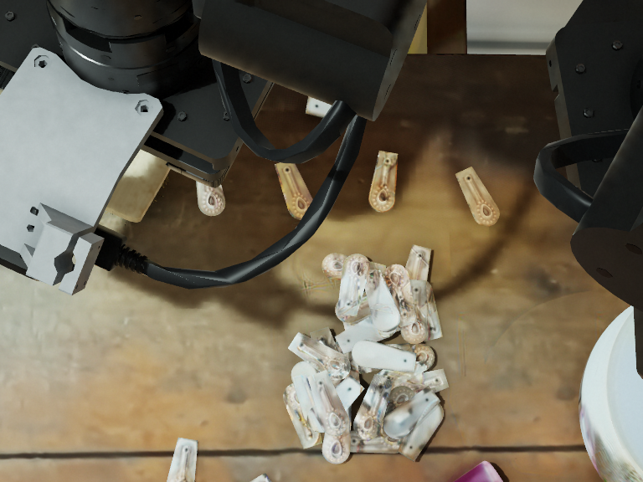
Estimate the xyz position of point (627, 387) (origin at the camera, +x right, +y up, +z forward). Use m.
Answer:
(0.125, -0.060, 0.657)

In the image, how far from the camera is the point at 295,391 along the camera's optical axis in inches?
26.79

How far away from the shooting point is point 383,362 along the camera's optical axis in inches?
26.96

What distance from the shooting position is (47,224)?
21.22 inches

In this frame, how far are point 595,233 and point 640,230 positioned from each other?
0.066 feet

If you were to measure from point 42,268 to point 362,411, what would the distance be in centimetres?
19.0

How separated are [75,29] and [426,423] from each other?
0.809ft

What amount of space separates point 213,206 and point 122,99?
14.0 cm

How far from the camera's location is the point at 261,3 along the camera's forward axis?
47.0 centimetres

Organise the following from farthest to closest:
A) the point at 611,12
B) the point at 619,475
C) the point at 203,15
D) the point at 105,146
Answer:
the point at 611,12, the point at 619,475, the point at 105,146, the point at 203,15

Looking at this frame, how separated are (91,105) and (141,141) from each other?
0.072 feet

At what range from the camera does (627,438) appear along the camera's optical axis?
0.65 m

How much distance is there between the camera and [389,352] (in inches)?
27.02

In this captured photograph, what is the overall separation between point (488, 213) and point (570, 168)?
0.538ft

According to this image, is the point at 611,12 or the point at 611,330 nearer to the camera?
the point at 611,330

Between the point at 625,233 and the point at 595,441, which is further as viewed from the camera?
the point at 595,441

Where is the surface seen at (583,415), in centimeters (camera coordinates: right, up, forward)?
(11.2, -7.5, 68.7)

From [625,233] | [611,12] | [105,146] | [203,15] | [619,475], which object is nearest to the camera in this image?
[625,233]

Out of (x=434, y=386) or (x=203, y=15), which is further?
(x=434, y=386)

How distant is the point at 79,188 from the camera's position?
1.838 feet

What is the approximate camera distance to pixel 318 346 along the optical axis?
2.248 ft

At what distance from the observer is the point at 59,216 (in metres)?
0.56

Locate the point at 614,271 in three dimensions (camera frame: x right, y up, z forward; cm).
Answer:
(8.4, -0.9, 45.8)
